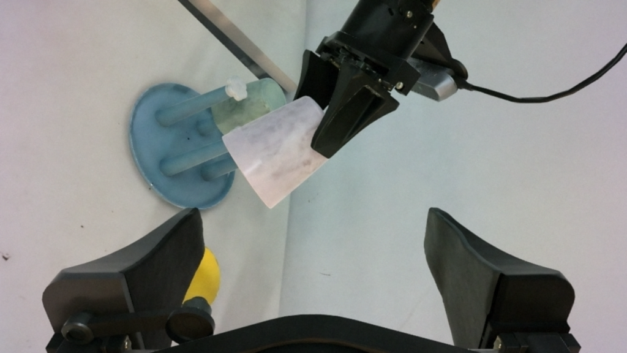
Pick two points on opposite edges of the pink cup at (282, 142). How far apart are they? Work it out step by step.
Real span ≈ 6.5 cm
Edge pixels: (264, 114), (306, 178)
Apparent span = √((306 − 264)² + (178 − 114)²) = 77 px
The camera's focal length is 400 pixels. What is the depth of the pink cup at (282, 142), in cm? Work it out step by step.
Depth = focal length × real span / apparent span = 400 × 6.5 / 77 = 33.8 cm
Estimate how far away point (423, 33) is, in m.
0.32
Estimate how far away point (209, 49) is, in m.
0.67
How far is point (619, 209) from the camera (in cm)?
45.6
